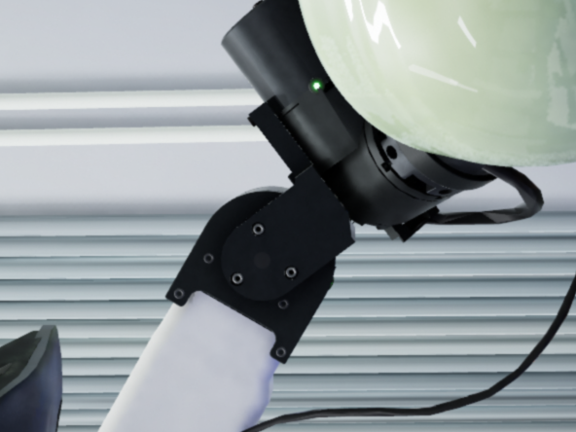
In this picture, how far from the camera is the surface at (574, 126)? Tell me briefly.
About 29.3 centimetres from the camera.

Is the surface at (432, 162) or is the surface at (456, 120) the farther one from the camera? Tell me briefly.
The surface at (432, 162), I'd say.

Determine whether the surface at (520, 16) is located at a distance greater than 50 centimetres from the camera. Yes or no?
no

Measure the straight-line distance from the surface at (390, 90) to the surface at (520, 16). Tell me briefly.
They're about 4.6 centimetres apart.

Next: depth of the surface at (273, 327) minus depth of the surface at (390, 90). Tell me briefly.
That's about 19.3 centimetres.

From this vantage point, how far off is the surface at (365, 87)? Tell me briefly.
I'd say 31.1 centimetres.

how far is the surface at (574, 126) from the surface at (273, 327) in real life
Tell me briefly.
About 22.9 centimetres.

